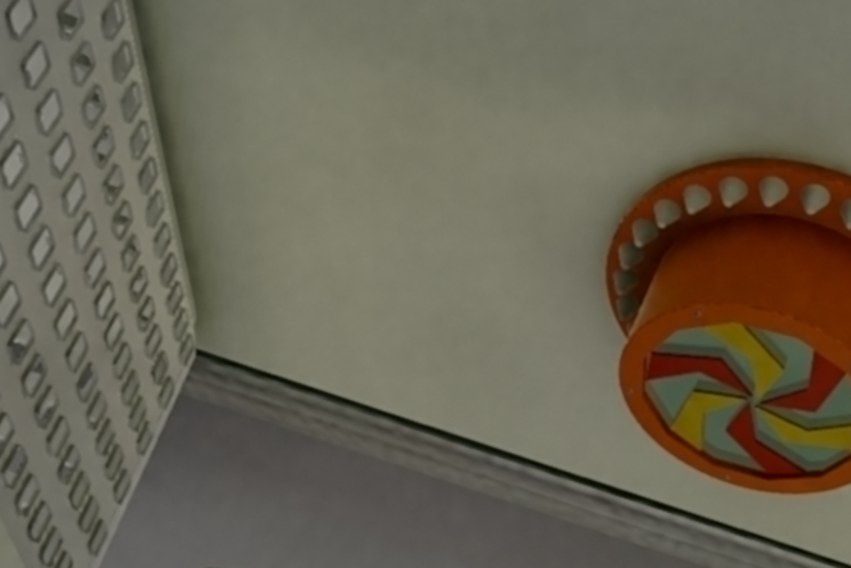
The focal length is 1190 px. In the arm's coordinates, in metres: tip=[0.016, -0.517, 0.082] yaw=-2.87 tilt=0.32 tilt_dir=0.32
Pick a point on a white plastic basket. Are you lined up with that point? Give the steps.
White plastic basket: pixel (20, 301)
Going straight down, the gripper lands at: (802, 29)
Error right in the picture: about -0.128 m
Error up in the picture: about -0.040 m
Picture right, in the arm's axes = (cos(yaw), sin(yaw)) = (cos(-2.87), sin(-2.87)) = (-0.963, -0.268)
Picture up, in the arm's axes = (-sin(yaw), cos(yaw)) = (0.268, -0.963)
Move = error right * picture right + error up * picture up = -0.128 * (-0.963, -0.268) + (-0.040) * (0.268, -0.963) = (0.113, 0.073) m
Target = tip + move = (0.016, -0.517) + (0.113, 0.073) = (0.129, -0.444) m
Distance to move = sqrt(0.113^2 + 0.073^2) = 0.135 m
Lined up (within 0.02 m)? 0.135 >= 0.02, so no
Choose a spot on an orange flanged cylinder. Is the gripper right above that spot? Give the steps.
Orange flanged cylinder: pixel (761, 278)
Going straight down, the gripper lands at: (802, 29)
Error right in the picture: about 0.002 m
Error up in the picture: about -0.040 m
Picture right, in the arm's axes = (cos(yaw), sin(yaw)) = (cos(-2.87), sin(-2.87)) = (-0.963, -0.268)
Picture up, in the arm's axes = (-sin(yaw), cos(yaw)) = (0.268, -0.963)
Move = error right * picture right + error up * picture up = 0.002 * (-0.963, -0.268) + (-0.040) * (0.268, -0.963) = (-0.013, 0.038) m
Target = tip + move = (0.016, -0.517) + (-0.013, 0.038) = (0.003, -0.479) m
Distance to move = sqrt((-0.013)^2 + 0.038^2) = 0.040 m
Lined up (within 0.02 m)? 0.040 >= 0.02, so no
